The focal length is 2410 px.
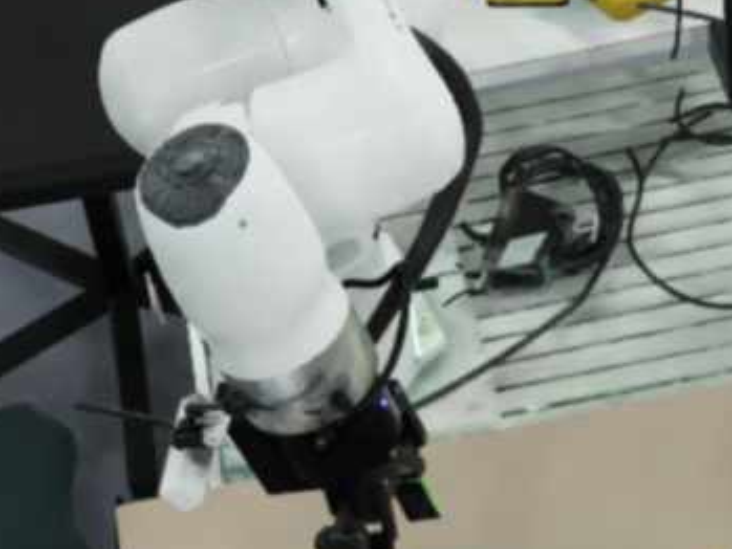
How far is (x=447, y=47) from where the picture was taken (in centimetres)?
210.8

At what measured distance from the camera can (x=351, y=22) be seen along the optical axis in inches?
55.77

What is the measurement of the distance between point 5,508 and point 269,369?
151.6 centimetres

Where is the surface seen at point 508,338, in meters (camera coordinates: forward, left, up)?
(2.048, -0.121, -0.054)

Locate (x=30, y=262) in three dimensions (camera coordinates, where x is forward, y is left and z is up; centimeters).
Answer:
(328.8, 45.5, 1.6)

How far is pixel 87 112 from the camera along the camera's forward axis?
9.182 ft

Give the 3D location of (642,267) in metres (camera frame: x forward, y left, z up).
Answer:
(2.076, -0.239, 0.006)

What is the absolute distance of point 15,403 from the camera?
313.4cm

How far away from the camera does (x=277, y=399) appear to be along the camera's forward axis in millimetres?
1403

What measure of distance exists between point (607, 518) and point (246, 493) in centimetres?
26.3

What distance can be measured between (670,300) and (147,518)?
0.541 metres

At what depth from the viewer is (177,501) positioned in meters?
1.497

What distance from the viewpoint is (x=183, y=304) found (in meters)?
1.374

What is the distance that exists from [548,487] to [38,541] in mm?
1220

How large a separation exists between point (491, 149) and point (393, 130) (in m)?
0.843

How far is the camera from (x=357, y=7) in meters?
1.418

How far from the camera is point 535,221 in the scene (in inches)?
82.17
